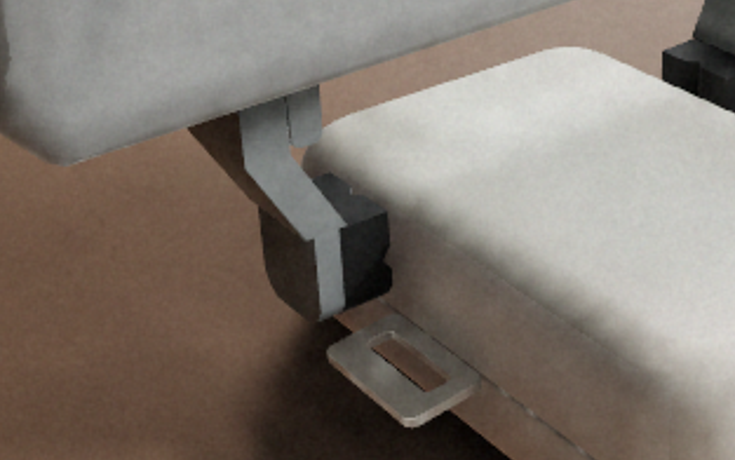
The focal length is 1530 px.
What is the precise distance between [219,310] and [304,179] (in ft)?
0.229

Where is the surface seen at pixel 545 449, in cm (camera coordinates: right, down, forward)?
(2.7, 3.3, 23.2)

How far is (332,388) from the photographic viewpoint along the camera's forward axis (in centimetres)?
27.3

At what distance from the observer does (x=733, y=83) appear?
0.284 m

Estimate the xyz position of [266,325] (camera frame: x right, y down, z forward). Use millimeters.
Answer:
(-19, 18, 293)

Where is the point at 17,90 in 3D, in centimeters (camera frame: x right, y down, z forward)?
(-4.4, -1.7, 19.3)

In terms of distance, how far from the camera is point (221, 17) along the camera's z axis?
20.5 centimetres

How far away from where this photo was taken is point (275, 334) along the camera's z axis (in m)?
0.290

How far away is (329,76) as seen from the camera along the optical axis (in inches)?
8.70

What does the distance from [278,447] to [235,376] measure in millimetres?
23

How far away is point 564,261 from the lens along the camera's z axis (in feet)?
0.755

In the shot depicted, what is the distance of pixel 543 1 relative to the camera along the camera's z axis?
238mm

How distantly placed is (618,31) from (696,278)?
0.636ft

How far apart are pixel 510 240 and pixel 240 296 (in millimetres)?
81

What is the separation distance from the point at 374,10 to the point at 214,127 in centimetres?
3.2

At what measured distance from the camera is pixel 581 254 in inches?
9.12

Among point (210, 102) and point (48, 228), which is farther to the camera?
point (48, 228)

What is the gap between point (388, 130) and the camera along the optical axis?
273 mm

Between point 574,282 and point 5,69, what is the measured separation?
87mm
